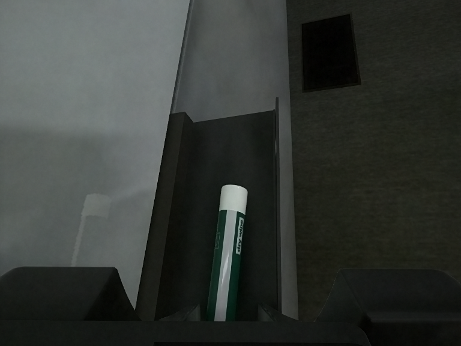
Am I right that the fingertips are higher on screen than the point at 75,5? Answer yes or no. no
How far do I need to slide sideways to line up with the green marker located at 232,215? right 0.2 cm
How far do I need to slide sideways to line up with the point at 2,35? left 8.2 cm
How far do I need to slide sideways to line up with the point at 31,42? left 7.9 cm
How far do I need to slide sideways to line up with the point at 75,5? left 7.4 cm
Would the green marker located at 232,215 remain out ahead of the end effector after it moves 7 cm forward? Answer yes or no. no
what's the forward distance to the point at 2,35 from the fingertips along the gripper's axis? about 0.9 cm
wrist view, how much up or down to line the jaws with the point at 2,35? up 13.0 cm
